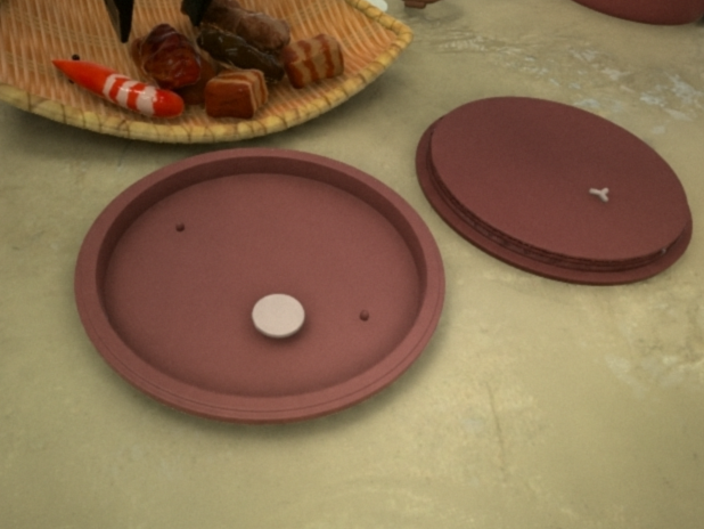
Given the dusty red round lid located at x=596, y=232 and the dusty red round disc located at x=265, y=326, return the one closer to the camera.
the dusty red round disc

Check whether the distance from the camera to the point at x=686, y=480 is below 32 centimeters.
yep

What's the distance to the point at x=572, y=273 from the camera position? Roughly is fine.
approximately 26 centimeters

